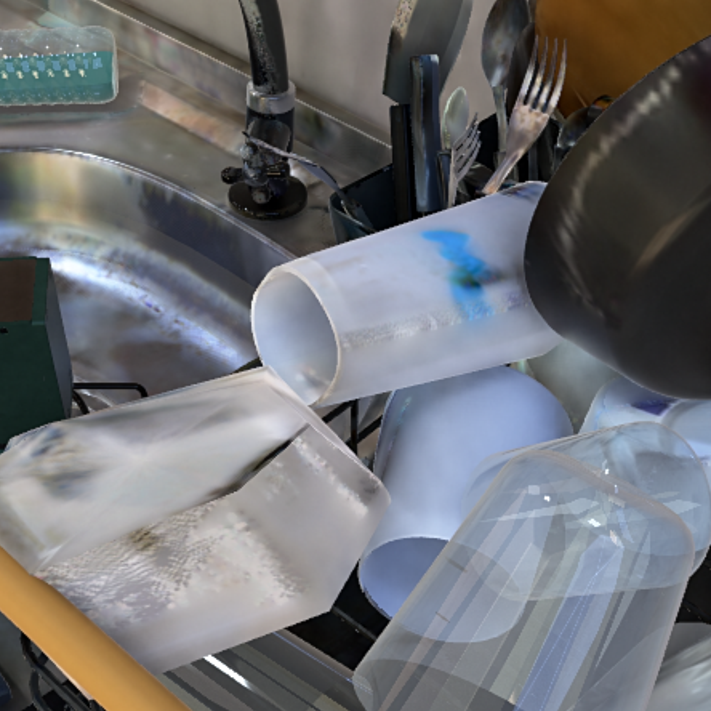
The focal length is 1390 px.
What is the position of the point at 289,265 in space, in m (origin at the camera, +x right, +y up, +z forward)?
(-0.025, 0.034, 0.526)

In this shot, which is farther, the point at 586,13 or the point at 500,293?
the point at 586,13

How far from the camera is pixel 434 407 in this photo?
1.929 feet

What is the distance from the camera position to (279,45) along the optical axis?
0.85 meters

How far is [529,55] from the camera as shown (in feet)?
2.36

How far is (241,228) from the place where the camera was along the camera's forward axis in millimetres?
904

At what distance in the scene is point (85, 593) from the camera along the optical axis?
439mm

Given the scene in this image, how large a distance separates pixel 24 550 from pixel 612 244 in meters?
0.23

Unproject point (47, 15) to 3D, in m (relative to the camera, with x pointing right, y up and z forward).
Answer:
(-0.246, 0.272, 1.114)

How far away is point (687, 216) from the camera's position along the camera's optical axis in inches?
18.56

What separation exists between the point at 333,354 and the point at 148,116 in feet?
1.59

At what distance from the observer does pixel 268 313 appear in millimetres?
561

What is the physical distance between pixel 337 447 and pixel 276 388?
0.125ft

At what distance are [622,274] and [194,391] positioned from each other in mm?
161

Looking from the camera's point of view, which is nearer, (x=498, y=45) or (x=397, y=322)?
(x=397, y=322)

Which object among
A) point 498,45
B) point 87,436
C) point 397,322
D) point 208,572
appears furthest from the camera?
point 498,45

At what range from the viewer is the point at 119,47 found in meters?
1.07
